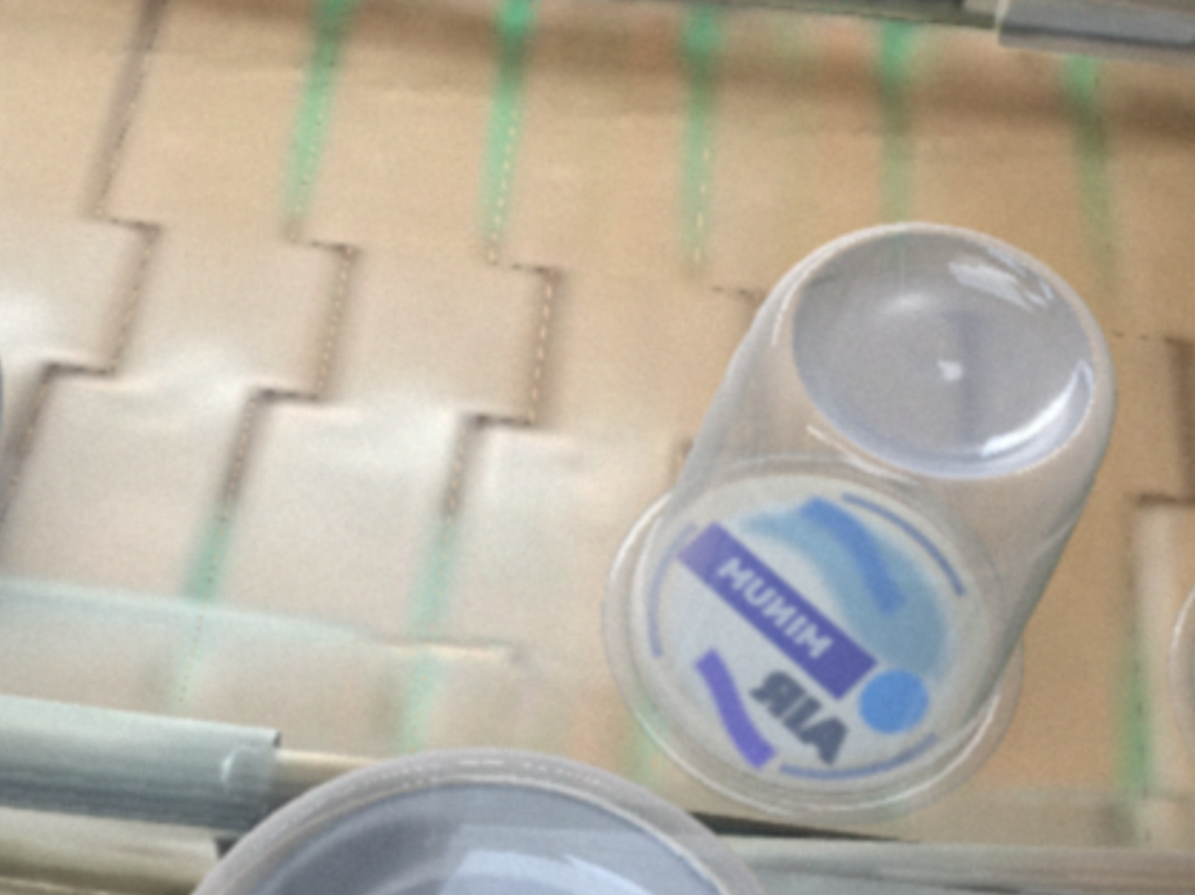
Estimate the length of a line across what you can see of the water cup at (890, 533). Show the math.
True size ≈ 5.1 cm
Edge pixels: (695, 436), (1037, 606)
Size in the image = √((1037 − 695)² + (606 − 436)²) = 382 px
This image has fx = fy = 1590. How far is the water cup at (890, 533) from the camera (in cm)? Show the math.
Distance from the camera = focal length × true size / size in the image = 1590 × 5.1 / 382 = 21.2 cm
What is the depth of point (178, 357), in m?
0.289
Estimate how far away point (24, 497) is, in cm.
27.5
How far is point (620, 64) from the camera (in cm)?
32.3
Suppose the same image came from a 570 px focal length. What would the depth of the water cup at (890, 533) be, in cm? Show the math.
Distance from the camera = focal length × true size / size in the image = 570 × 5.1 / 382 = 7.6 cm
